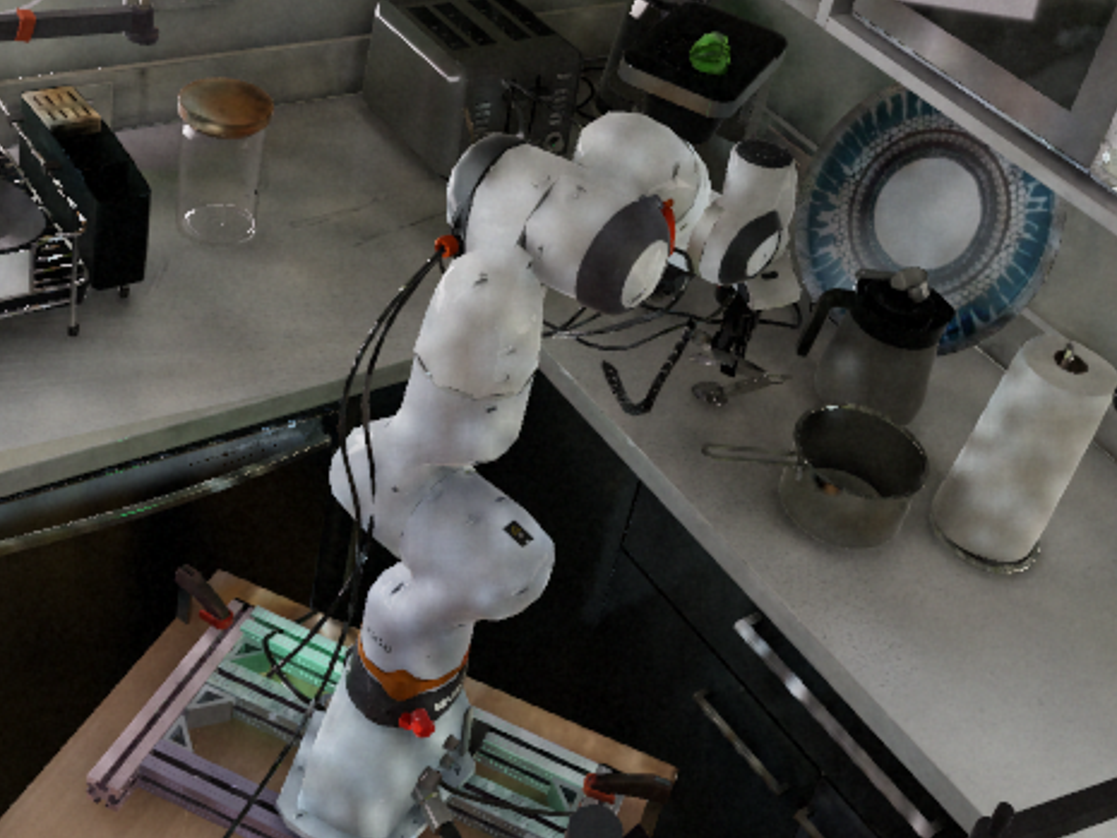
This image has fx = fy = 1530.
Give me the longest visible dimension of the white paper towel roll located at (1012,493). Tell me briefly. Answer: About 0.30 m, I think.
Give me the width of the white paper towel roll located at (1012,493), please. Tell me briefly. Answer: 0.13 m, roughly.
